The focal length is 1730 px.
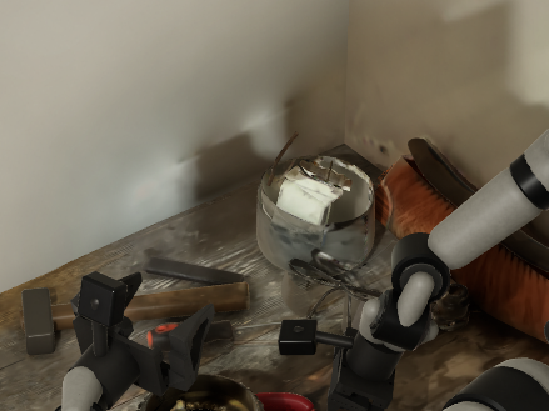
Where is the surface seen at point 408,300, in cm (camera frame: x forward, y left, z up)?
(186.9, -14.4, -10.2)

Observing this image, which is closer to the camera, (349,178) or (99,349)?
(99,349)

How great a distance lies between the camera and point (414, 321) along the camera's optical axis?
188.0 cm

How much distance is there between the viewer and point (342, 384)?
6.375 ft

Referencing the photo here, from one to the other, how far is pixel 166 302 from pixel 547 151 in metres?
0.609

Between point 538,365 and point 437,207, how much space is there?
72.2cm

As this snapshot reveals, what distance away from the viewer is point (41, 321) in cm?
217.2

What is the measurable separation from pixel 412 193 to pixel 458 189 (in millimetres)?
66

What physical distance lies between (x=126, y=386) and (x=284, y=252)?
0.597 metres

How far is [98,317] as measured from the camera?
65.12 inches

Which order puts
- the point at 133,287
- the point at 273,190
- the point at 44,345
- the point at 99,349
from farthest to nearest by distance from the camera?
the point at 273,190
the point at 44,345
the point at 133,287
the point at 99,349

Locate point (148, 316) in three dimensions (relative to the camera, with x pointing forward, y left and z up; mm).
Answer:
(2212, 161, -142)

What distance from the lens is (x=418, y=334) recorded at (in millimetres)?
1882

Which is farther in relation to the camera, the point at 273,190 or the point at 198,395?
the point at 273,190

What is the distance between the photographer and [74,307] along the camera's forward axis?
1.742 metres

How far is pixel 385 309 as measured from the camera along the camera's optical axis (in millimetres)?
1880

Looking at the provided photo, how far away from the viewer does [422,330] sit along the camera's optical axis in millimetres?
1882
